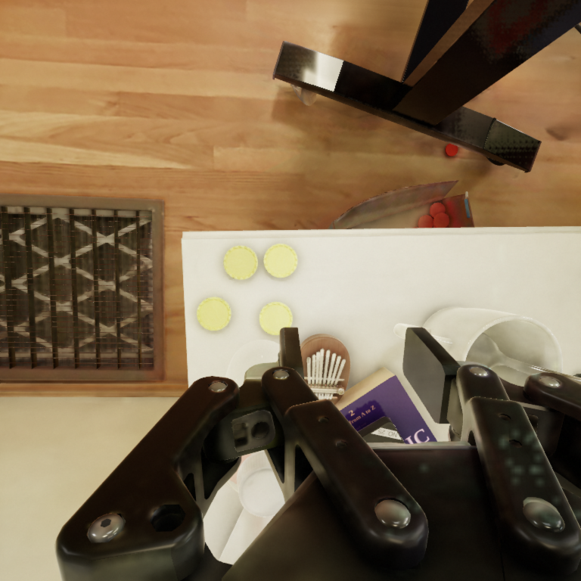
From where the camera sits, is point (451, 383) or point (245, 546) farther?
point (245, 546)

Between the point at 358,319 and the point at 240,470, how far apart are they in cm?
22.0

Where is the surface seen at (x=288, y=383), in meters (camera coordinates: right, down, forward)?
(-0.001, 0.027, 0.112)

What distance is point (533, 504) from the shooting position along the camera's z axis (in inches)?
2.63

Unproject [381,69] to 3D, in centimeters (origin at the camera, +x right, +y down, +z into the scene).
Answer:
(22.3, -53.9, 96.0)

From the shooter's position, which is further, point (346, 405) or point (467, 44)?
point (467, 44)

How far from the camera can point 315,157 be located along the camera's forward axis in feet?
3.19

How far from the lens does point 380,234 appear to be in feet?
1.26

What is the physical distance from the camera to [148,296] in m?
1.02

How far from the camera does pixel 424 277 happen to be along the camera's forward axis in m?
0.39

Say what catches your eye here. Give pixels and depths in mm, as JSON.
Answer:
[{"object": "yellow disc", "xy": [210, 317], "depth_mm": 371}]

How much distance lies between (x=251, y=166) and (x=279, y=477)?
0.93 meters

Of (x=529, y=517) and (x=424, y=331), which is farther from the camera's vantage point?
(x=424, y=331)

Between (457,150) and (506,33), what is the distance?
50.6 cm

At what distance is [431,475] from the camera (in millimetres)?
83

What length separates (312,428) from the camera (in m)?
0.09

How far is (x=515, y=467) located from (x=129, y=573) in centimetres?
7.2

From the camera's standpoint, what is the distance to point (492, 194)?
101.7 cm
